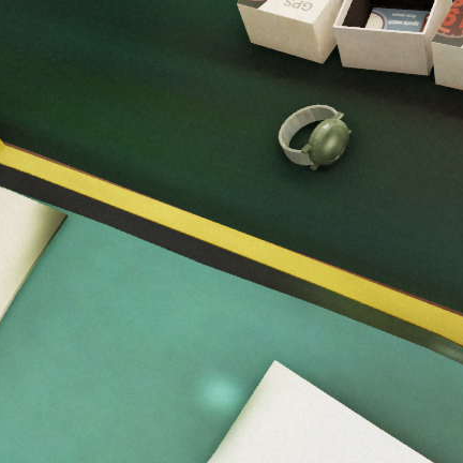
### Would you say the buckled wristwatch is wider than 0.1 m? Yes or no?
no

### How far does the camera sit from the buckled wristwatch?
I'd estimate 0.769 m.

